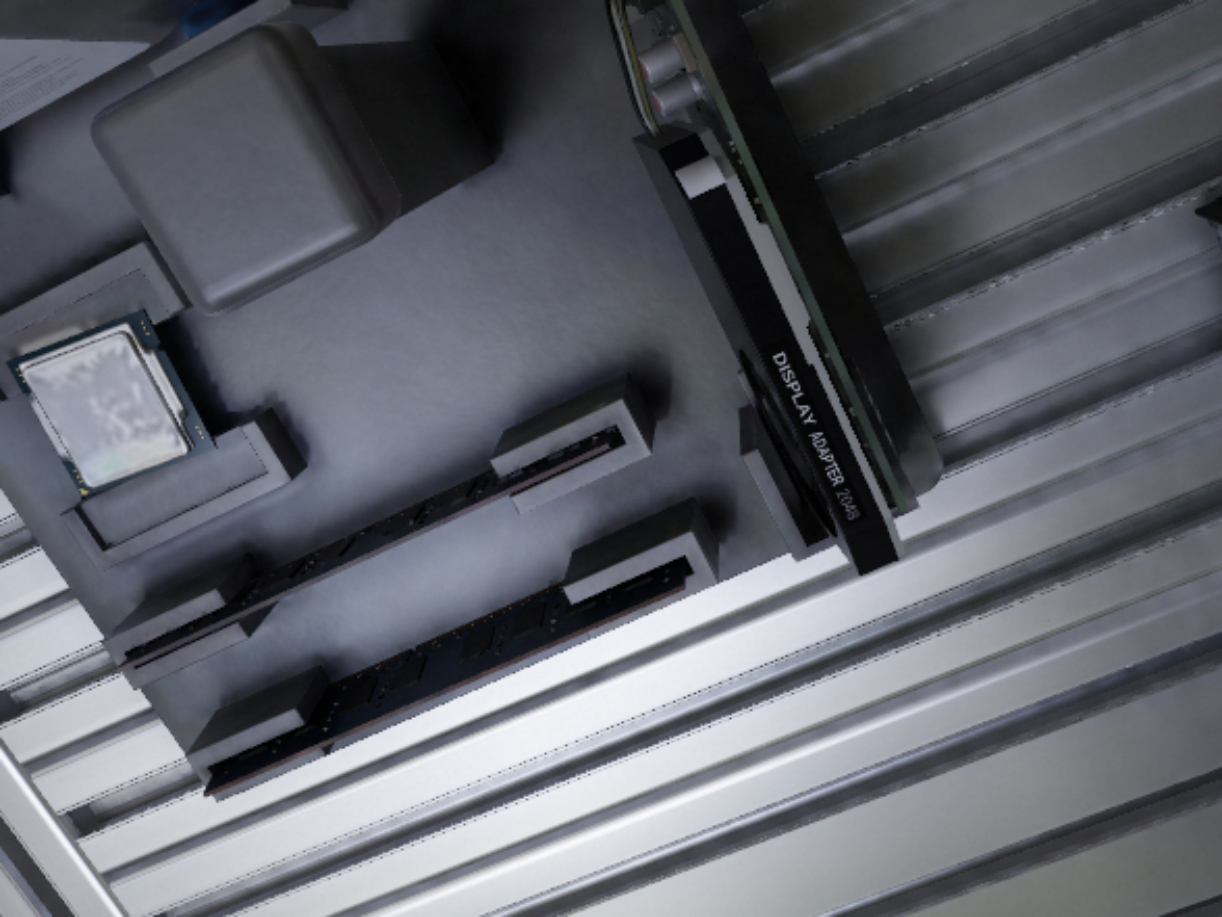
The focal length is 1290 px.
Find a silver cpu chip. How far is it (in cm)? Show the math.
Location: (125, 412)
Edge pixels: (74, 334), (148, 473)
Size in pixels = √((148 − 74)² + (473 − 334)²) = 157 px
Actual size ≈ 3.7 cm
Distance from the camera = focal length × actual size ÷ size in pixels = 1290 × 3.7 ÷ 157 = 30.4 cm
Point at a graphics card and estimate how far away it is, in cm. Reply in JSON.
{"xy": [794, 408], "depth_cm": 23.8}
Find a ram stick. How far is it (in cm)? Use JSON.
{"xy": [262, 587], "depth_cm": 31.4}
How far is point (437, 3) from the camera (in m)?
0.29
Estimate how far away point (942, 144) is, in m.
0.30
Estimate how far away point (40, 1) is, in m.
0.21
